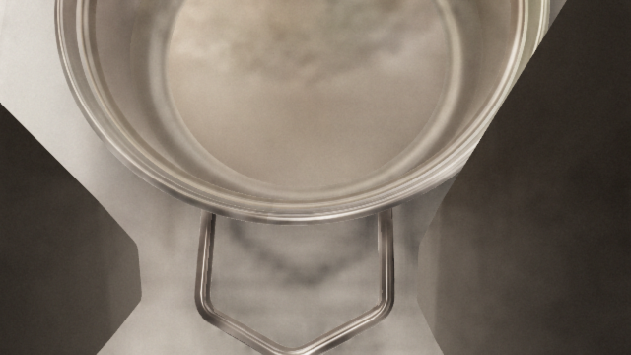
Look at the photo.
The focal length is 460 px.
Query: Need depth of the spot at pixel (205,65) from the camera. Answer in centimeters.
Result: 12.1 centimeters
Query: What's the distance to the spot at pixel (620,228) from the camera position (centimeters)?
Result: 3.4 centimeters
Query: How far do you reckon the spot at pixel (417,13) is from the spot at pixel (182,38) (centimeters)?
Result: 6.3 centimeters
Query: Could you tell me how far apart the spot at pixel (521,51) and the spot at pixel (382,11) really are (centimeters)?
Result: 4.4 centimeters
Query: More than 7 centimeters between the camera and the spot at pixel (417,13)? Yes or no?
Result: Yes
